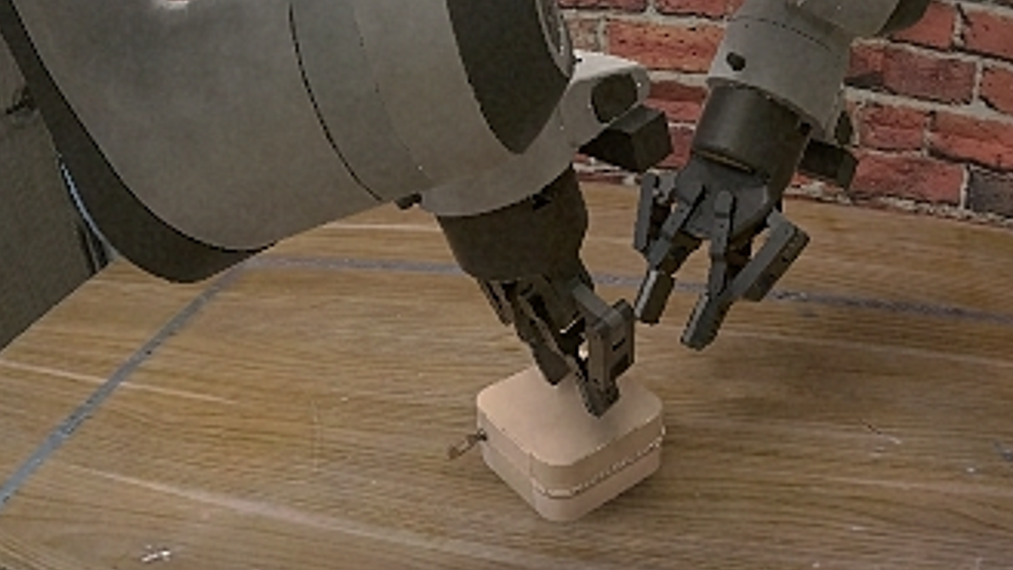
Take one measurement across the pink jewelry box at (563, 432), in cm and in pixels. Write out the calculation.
Real span ≈ 11.7 cm
Endpoints: (489, 385), (639, 480)
Span in pixels = sqrt((639 - 489)^2 + (480 - 385)^2) = 178 px
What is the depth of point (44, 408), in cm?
55.0
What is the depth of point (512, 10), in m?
0.19
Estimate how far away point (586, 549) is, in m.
0.44
